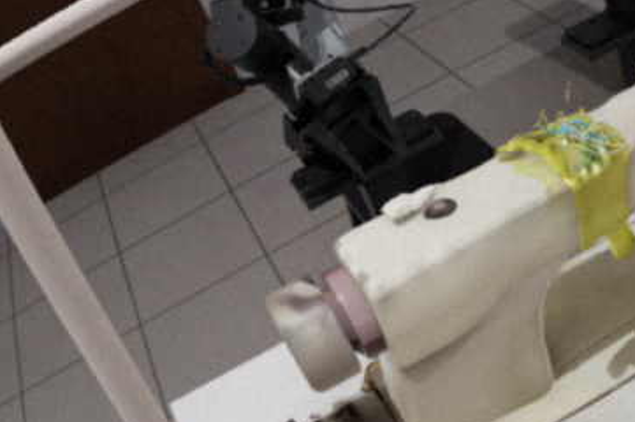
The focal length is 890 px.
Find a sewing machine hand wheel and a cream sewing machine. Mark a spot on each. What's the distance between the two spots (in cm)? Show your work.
Sewing machine hand wheel: at (329, 350), depth ≈ 71.4 cm
Cream sewing machine: at (477, 364), depth ≈ 77.5 cm
Difference in the image plane ≈ 13.6 cm
Depth difference = 77.5 − 71.4 = 6.1 cm
Distance = √(difference in the image plane² + depth difference²) = √(13.6² + 6.1²) = 14.9 cm
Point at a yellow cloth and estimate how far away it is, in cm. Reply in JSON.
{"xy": [611, 178], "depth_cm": 69.6}
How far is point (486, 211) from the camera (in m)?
0.693
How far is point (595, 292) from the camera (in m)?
0.881
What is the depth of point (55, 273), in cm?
32.1
